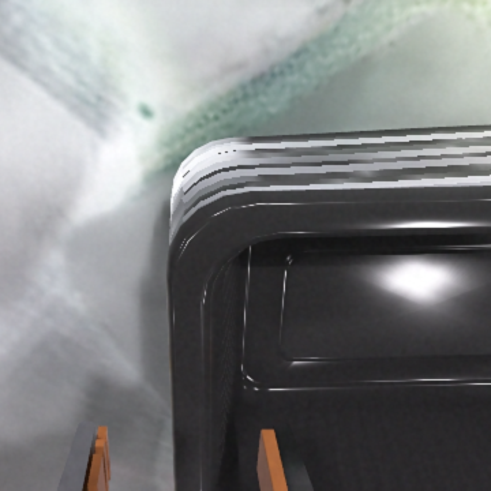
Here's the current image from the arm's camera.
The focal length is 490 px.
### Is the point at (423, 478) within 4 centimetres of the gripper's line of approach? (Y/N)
N

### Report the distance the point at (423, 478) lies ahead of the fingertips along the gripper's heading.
The point at (423, 478) is 2.9 centimetres ahead.

